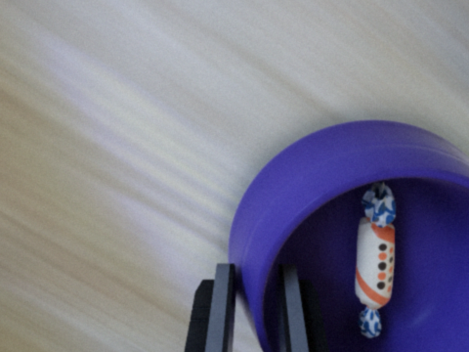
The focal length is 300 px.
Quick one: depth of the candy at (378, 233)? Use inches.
4.6
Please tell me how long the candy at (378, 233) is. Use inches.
2.7
